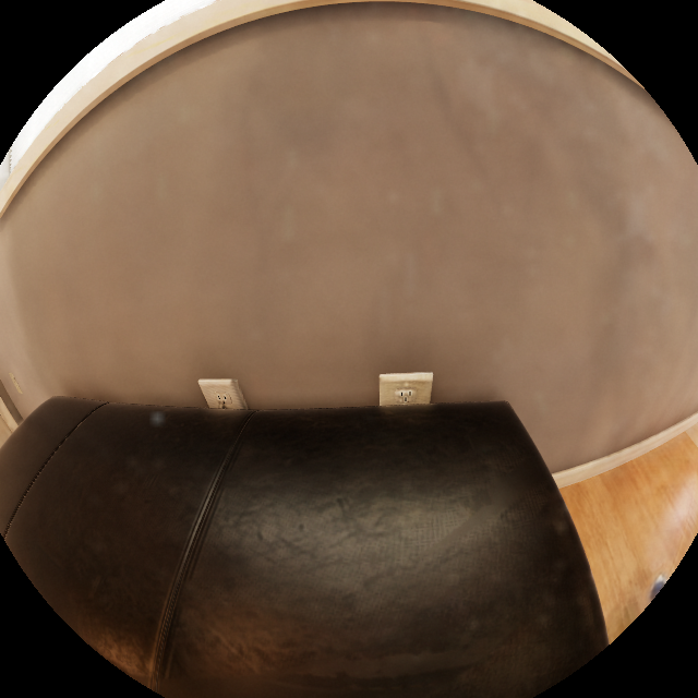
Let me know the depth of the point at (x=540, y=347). ~356 millimeters
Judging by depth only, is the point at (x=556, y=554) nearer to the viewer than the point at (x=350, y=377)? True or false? true
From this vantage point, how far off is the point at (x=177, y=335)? ~379 millimeters
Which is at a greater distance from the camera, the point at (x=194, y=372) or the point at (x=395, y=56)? the point at (x=194, y=372)
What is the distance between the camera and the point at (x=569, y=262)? ~285 millimeters
